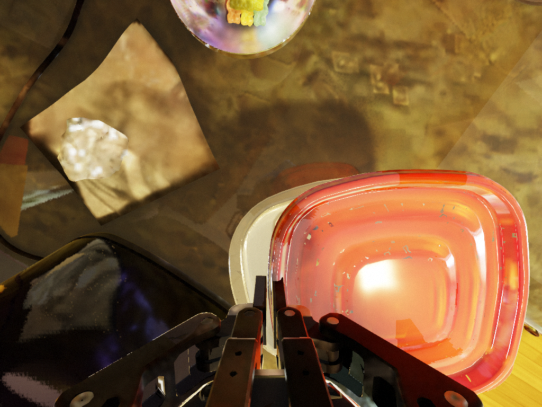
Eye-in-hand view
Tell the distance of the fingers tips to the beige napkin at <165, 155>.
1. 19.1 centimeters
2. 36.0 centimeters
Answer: 1.
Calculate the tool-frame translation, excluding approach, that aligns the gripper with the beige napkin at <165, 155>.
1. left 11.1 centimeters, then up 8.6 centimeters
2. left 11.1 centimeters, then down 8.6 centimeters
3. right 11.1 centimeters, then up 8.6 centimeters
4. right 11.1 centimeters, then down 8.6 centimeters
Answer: 1.
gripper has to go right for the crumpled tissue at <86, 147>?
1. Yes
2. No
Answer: 2.
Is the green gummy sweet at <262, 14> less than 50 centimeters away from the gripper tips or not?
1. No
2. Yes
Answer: 2.
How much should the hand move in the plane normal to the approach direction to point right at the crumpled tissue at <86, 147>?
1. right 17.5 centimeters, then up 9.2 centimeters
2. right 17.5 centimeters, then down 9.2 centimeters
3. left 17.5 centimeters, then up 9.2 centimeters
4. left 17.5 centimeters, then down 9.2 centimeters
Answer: 3.
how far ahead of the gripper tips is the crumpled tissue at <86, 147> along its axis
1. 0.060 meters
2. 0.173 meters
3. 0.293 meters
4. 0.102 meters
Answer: 4.
